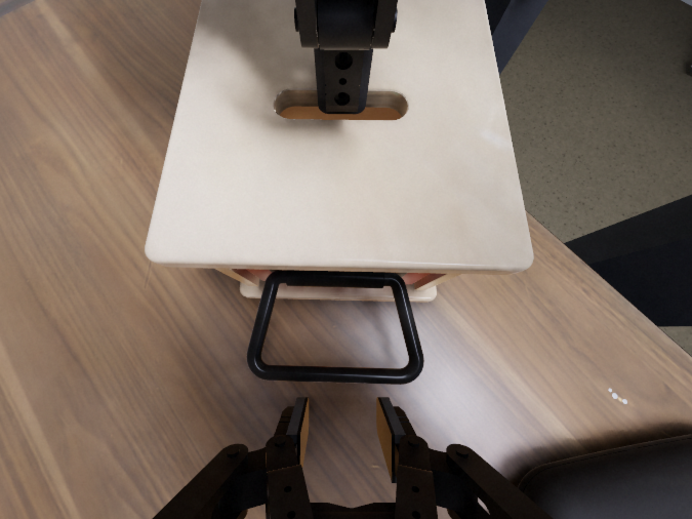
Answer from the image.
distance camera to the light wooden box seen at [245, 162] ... 107 mm
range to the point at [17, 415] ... 173 mm
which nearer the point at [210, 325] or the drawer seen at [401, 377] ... the drawer seen at [401, 377]
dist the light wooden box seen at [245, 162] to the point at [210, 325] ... 141 mm
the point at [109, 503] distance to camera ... 163 mm
